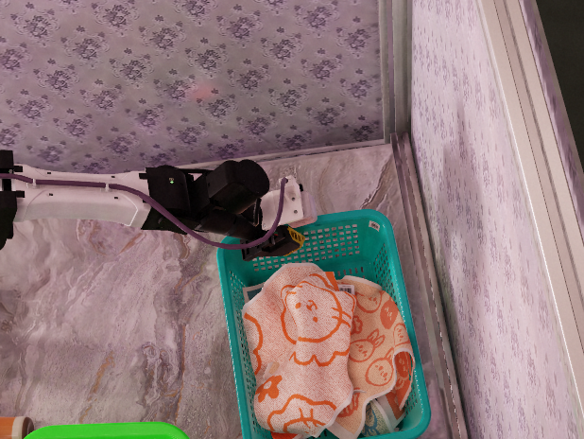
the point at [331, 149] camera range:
2.20m.
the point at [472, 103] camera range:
1.40m.
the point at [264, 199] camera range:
1.84m.
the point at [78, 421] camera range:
1.93m.
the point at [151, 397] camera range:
1.94m.
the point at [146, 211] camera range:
1.71m.
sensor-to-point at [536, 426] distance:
1.28m.
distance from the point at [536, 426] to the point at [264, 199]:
0.67m.
